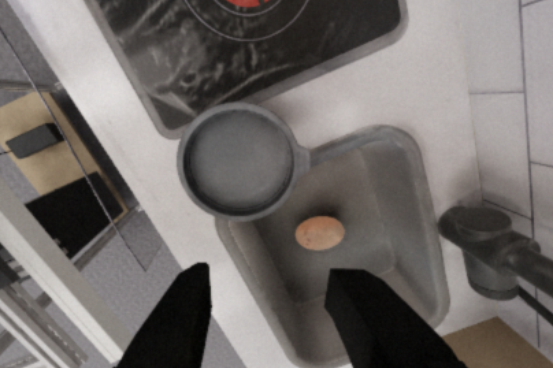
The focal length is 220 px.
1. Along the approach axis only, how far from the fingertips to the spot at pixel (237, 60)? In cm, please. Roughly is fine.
10
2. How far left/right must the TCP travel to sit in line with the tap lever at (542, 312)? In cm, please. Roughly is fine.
21 right
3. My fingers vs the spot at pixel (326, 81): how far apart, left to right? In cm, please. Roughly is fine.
5 right
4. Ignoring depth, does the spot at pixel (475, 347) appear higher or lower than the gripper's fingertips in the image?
lower
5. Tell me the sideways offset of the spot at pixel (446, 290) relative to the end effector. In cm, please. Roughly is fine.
18 right
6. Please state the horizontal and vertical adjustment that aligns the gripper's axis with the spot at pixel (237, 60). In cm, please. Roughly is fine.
2 left; 10 up
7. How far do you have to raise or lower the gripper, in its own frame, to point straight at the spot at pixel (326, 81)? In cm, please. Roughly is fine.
9 up
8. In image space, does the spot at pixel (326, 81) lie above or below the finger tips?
above
